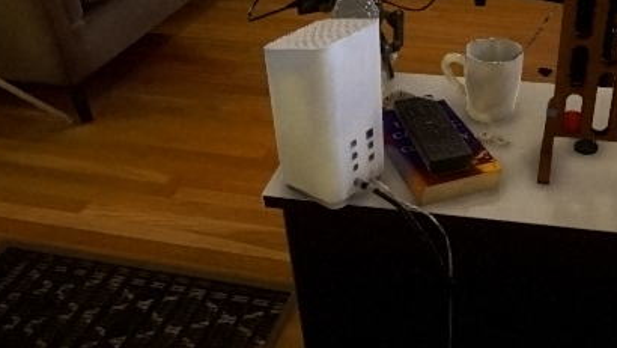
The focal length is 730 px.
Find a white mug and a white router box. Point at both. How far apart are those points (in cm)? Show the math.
White mug: pixel (482, 95), depth ≈ 101.6 cm
White router box: pixel (330, 136), depth ≈ 82.4 cm
Gap across the image ≈ 20.2 cm
Depth gap = 101.6 − 82.4 = 19.2 cm
Distance = √(gap across the image² + depth gap²) = √(20.2² + 19.2²) = 27.9 cm
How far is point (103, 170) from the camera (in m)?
2.076
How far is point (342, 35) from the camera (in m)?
0.792
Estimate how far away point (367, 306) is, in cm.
101.0
